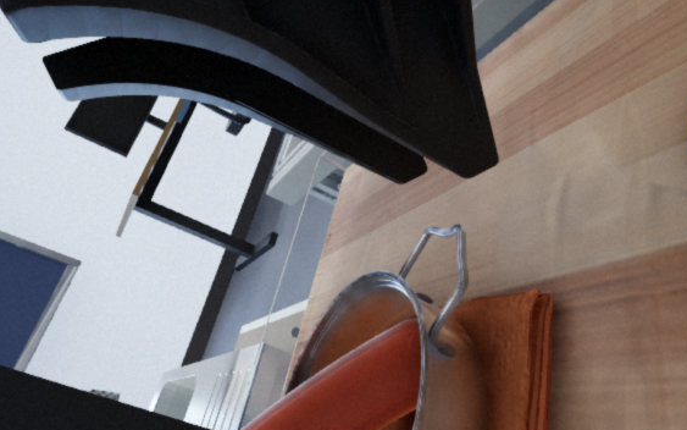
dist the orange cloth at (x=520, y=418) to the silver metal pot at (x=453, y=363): 23mm
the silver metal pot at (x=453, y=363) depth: 155mm
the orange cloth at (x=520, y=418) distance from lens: 142mm
